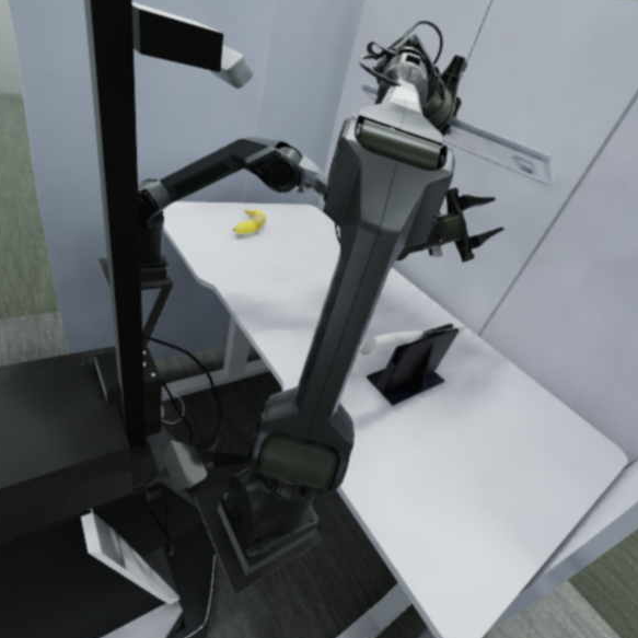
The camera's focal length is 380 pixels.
Is the yellow banana at (x=252, y=228) in front of the black knife stand at (x=410, y=370), as seen from the camera? Yes or no? Answer: No
Along the viewing direction, how far away is the white cutting board at (x=479, y=138)? Answer: ~64.0 centimetres
How far into the scene is point (x=547, y=424), counting from the camera? Answer: ~75.6 centimetres
Where along the depth axis is point (x=290, y=338), counting from the camera? Answer: ~76.8 centimetres
quick check: point (x=545, y=519) or point (x=456, y=566) closer to cam? Answer: Point (x=456, y=566)
I'd like the distance from the camera to point (x=364, y=127). Answer: ~30.4 centimetres
